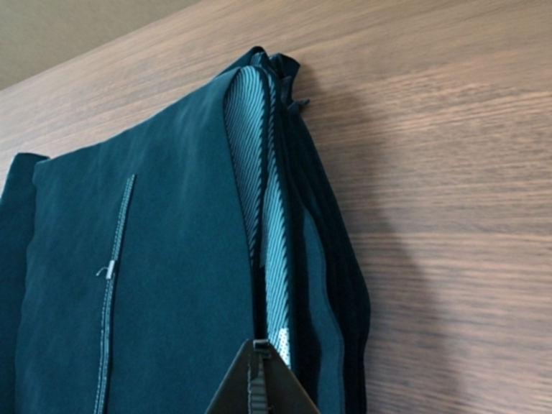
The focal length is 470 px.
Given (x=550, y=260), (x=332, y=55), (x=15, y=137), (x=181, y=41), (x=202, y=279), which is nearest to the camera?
(x=550, y=260)

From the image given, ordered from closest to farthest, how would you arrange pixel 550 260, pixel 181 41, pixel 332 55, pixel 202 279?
pixel 550 260 → pixel 202 279 → pixel 332 55 → pixel 181 41

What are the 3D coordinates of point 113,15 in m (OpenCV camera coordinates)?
(-0.169, -0.199, 0.484)

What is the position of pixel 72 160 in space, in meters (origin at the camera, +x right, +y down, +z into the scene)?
(-0.141, -0.032, 0.321)

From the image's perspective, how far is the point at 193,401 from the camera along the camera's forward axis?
191 millimetres

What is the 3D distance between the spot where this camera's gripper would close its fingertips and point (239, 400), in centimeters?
3.2

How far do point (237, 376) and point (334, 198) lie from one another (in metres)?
0.158

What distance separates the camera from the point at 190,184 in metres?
0.231

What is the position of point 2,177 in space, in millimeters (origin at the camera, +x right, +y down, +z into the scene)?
(-314, -33, 534)

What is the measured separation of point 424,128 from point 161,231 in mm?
145

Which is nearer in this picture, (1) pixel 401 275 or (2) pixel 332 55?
(1) pixel 401 275

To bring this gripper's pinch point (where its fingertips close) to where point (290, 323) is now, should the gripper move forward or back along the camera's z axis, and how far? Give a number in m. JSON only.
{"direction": "forward", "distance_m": 0.077}

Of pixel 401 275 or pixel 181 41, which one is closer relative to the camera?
pixel 401 275

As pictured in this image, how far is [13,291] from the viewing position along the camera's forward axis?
29.2 centimetres

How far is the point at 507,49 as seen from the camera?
229 millimetres

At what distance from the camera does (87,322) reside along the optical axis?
9.69 inches

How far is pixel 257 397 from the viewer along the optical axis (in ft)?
0.218

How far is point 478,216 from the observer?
20.2cm

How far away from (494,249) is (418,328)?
0.045 m

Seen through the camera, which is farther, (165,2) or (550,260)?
(165,2)

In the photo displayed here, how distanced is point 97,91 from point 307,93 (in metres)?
0.284

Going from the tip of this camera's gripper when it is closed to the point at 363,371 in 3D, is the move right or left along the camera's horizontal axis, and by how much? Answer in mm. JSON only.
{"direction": "right", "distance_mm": 39}

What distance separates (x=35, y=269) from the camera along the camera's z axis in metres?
0.292

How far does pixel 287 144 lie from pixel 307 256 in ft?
0.232

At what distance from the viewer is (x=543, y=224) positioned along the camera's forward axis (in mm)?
185

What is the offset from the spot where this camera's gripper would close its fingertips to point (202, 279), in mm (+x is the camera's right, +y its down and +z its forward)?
(-29, 0, 112)

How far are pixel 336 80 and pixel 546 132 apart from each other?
0.417 ft
